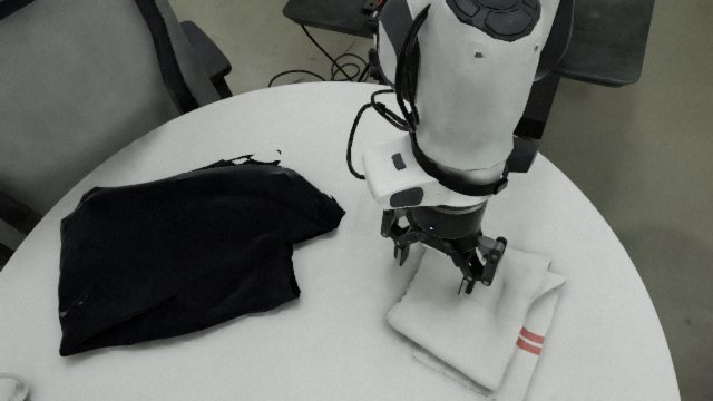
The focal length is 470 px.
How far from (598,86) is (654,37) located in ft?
1.131

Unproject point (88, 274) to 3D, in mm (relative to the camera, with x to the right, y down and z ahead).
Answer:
(-361, 100, 629)

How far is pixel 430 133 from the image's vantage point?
15.63 inches

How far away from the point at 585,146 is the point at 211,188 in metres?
1.329

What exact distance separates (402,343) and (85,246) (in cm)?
44.7

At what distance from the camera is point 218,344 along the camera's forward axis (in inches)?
23.66

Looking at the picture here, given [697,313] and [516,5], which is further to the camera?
[697,313]

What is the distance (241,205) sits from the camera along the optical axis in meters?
0.657

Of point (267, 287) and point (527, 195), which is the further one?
point (527, 195)

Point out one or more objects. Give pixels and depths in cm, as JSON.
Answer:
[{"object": "white mug", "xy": [15, 378], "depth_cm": 57.0}]

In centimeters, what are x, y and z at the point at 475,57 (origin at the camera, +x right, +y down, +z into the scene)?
(8.3, -10.0, 32.7)

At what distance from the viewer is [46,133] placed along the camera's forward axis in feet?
2.296

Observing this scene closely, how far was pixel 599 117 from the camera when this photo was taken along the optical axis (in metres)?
1.619

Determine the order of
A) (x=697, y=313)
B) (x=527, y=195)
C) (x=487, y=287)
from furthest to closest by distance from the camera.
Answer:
(x=697, y=313), (x=527, y=195), (x=487, y=287)

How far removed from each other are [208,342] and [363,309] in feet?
0.672

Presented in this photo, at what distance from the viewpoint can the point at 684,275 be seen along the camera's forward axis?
130.2 cm

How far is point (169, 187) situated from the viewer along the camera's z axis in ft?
2.257

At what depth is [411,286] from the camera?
0.593 meters
